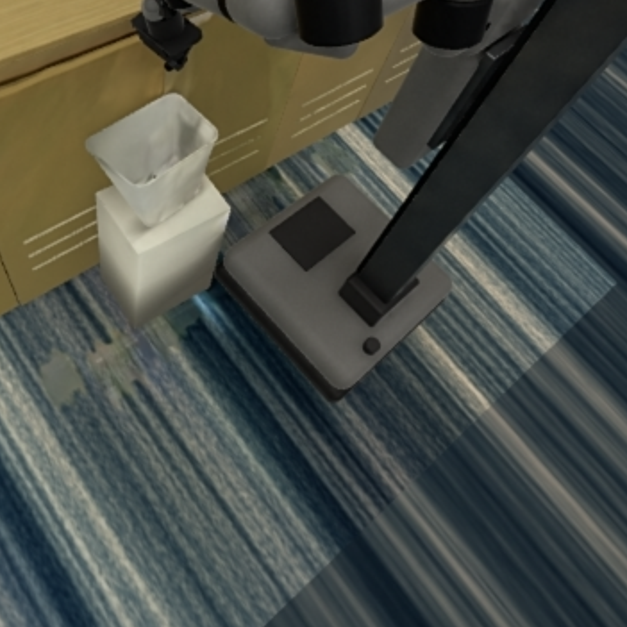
the white bin @ 147,136 width (real): 23 cm
the white bin @ 147,136 depth value: 129 cm
measured distance the white bin @ 147,136 to the white block @ 142,288: 37 cm
